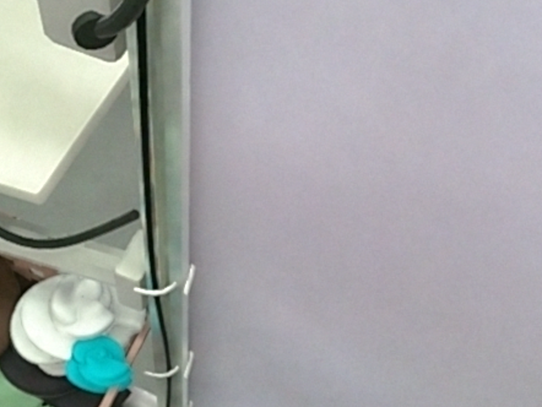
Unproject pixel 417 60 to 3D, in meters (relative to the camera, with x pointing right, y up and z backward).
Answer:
(0.065, 0.063, -0.339)

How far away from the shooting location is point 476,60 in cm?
32.6

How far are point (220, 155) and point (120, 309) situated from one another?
0.965 ft

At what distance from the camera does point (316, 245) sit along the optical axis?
49.5 cm

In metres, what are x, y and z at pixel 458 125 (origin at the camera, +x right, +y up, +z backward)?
(0.088, 0.037, -0.362)

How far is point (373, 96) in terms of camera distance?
0.37 metres

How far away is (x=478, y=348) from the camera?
20.61 inches

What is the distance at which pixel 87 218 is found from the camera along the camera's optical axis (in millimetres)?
1858

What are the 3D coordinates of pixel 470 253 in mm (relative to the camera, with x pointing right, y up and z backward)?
(112, -27, -440)

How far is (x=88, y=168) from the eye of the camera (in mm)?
1933

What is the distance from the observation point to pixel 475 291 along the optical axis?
470mm

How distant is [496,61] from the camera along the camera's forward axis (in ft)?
1.06

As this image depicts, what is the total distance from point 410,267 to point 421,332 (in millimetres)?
79

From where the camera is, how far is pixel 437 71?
34.0 centimetres

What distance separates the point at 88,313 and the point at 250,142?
309 mm

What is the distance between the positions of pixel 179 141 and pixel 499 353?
0.26 meters
